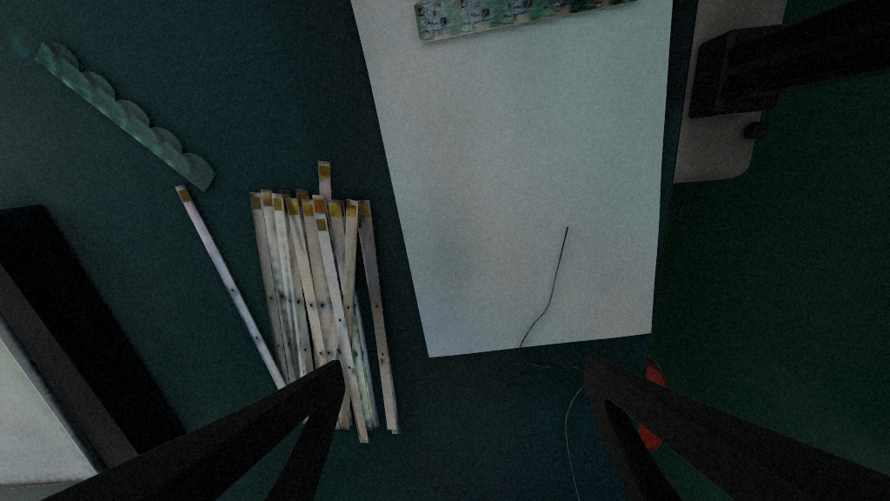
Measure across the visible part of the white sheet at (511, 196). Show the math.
Real size: about 25.0 cm
Opposite edges: (511, 26), (511, 348)
Apparent size = 348 - 26 = 322 px
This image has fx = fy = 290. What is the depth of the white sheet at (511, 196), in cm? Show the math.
Distance = focal length * real size / apparent size = 290 * 25.0 / 322 = 22.5 cm
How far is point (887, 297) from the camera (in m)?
1.05
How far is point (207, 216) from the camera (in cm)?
24.0
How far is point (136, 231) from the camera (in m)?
0.25
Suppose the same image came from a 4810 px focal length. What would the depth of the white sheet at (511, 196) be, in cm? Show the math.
Distance = focal length * real size / apparent size = 4810 * 25.0 / 322 = 373.4 cm
